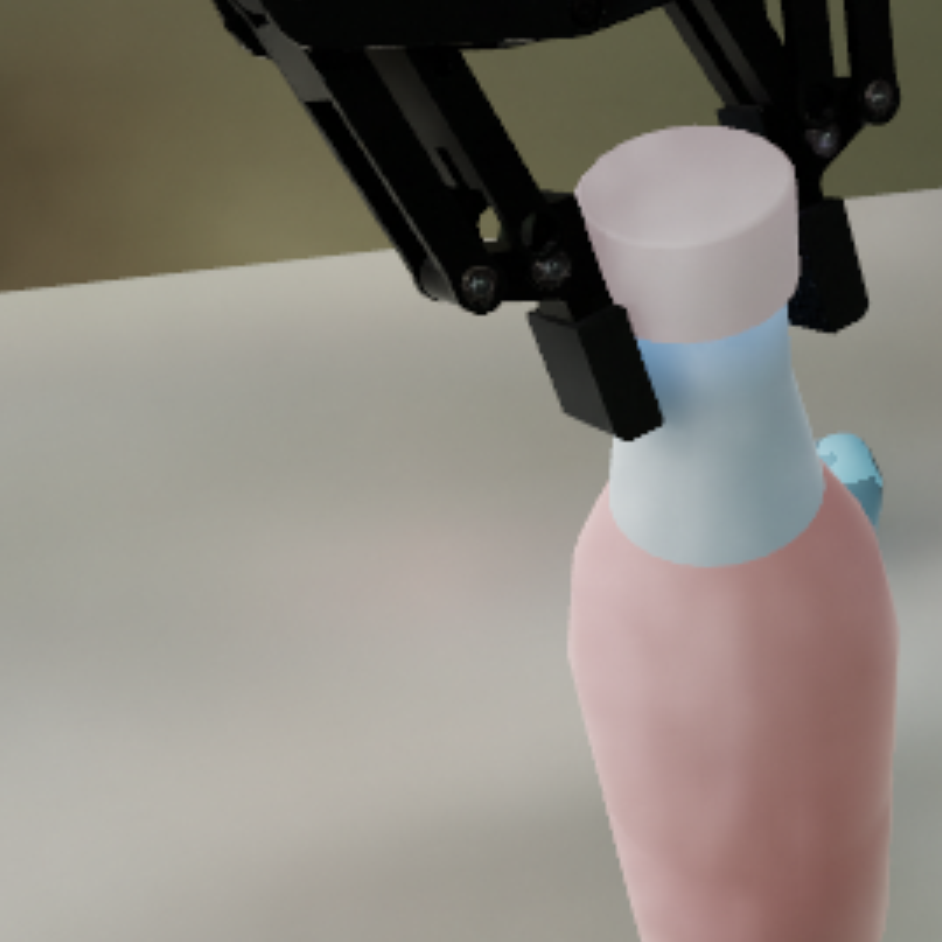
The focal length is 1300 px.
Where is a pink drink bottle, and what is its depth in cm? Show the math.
Pixel: (754, 730)
Edge pixels: (581, 711), (899, 631)
Apparent span = sqrt((899 - 581)^2 + (711 - 631)^2) = 328 px
Real span ≈ 5.9 cm
Distance from the camera = focal length * real span / apparent span = 1300 * 5.9 / 328 = 23.4 cm
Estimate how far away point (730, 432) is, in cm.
19.1
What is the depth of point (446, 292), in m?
0.168
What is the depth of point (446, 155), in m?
0.170
